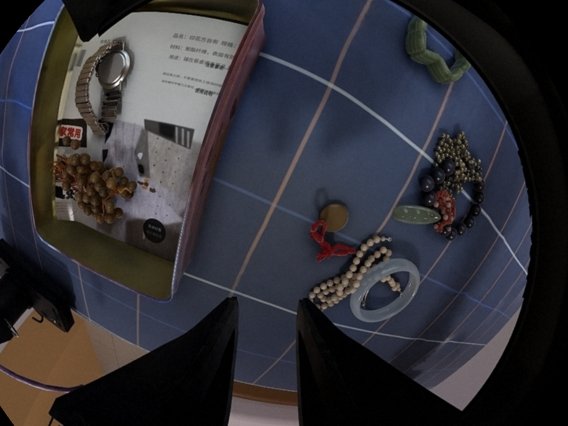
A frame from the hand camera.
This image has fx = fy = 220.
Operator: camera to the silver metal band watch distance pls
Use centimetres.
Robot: Approx. 9.9 cm.
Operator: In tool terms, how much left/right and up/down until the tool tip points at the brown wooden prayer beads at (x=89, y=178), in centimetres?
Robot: 14.1 cm to the left, then 5.4 cm up.
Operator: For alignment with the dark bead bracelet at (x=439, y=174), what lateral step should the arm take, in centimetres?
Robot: 13.4 cm to the right.
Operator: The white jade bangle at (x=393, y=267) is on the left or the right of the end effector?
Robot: Right.
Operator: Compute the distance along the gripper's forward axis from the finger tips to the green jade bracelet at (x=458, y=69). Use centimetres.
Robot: Approx. 6.2 cm.
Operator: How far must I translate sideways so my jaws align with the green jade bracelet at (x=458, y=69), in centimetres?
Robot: 14.1 cm to the right.
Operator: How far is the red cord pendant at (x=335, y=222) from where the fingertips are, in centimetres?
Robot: Approx. 9.6 cm.
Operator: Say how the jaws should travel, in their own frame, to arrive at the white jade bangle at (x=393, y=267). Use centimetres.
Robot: 10.4 cm to the right, then 2.4 cm down, then 6.7 cm forward.
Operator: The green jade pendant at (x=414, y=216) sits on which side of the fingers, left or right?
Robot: Right.
